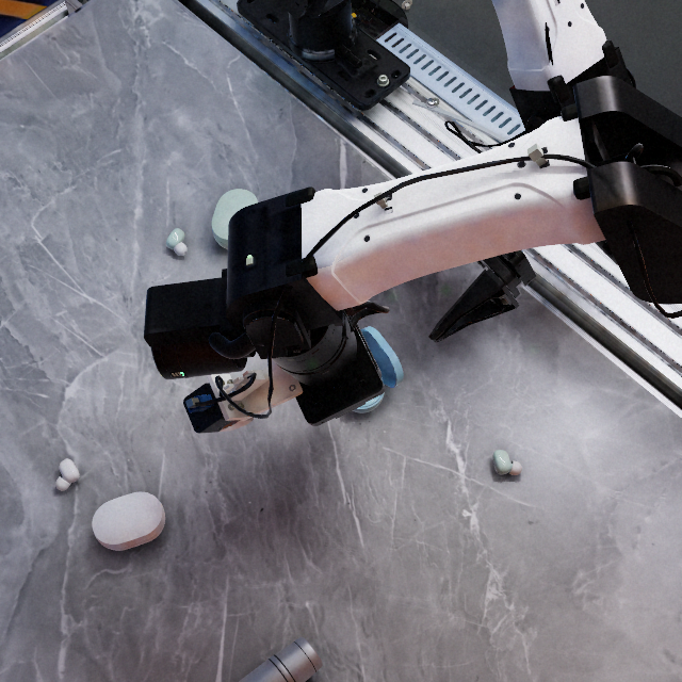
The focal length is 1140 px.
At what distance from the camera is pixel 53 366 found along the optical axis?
1.044 m

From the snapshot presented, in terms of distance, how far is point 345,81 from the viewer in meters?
1.156

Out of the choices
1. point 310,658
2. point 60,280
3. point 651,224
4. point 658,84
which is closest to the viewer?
point 651,224

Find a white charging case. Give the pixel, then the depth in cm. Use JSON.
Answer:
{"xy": [141, 524], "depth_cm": 93.9}

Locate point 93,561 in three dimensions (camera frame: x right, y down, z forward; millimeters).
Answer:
(-207, 184, 954)

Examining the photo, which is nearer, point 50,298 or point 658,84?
point 50,298

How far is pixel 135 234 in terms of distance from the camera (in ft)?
3.639

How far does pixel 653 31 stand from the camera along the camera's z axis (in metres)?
1.209

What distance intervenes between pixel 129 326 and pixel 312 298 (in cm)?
39.8

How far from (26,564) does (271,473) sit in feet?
0.714

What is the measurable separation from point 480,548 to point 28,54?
71.7 centimetres

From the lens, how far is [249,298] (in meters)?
0.703

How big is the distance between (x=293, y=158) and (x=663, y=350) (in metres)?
0.406

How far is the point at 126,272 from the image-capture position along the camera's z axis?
108.9cm

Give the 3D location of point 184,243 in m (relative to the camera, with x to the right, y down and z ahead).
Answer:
(-0.151, -0.094, 1.102)

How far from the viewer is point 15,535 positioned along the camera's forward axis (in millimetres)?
968

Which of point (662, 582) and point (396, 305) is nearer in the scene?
point (662, 582)

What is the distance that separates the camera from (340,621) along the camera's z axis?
3.023ft

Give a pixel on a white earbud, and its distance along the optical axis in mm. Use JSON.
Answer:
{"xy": [65, 465], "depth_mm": 981}
